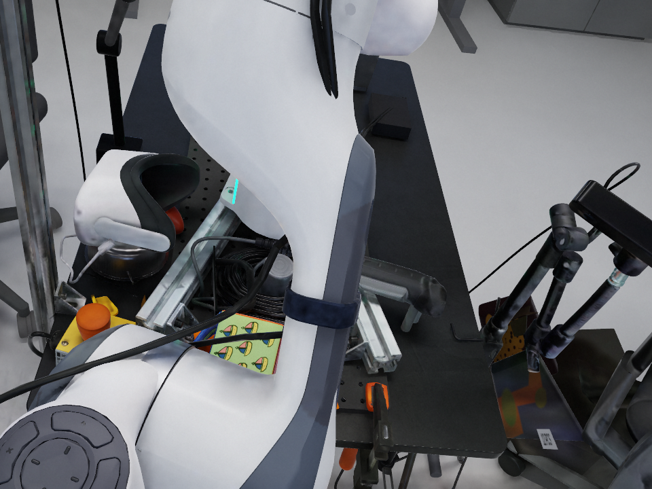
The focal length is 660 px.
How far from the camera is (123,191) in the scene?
833 mm

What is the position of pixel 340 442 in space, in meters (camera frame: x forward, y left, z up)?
(0.813, -0.018, -0.245)

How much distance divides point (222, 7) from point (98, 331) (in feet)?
1.689

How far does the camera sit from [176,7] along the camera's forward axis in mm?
348

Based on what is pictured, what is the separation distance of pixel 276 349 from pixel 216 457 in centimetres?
37.9

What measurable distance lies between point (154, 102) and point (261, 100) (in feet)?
3.188

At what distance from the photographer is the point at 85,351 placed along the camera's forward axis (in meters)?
0.401

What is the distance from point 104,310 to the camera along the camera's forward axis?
756mm

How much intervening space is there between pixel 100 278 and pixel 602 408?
0.913 metres

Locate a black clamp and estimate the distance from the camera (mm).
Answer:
(383,442), 771 mm

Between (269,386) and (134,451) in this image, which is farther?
(269,386)

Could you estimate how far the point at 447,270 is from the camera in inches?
42.17

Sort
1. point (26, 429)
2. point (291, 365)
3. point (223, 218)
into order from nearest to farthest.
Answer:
point (26, 429) < point (291, 365) < point (223, 218)

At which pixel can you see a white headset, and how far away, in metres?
(105, 199), 0.825 metres

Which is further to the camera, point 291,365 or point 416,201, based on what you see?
point 416,201

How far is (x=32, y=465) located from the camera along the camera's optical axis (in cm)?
31.0

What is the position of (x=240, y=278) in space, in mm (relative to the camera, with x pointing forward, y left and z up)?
(901, 119, -46)

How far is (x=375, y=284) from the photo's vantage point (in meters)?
0.904

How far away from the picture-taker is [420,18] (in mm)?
725
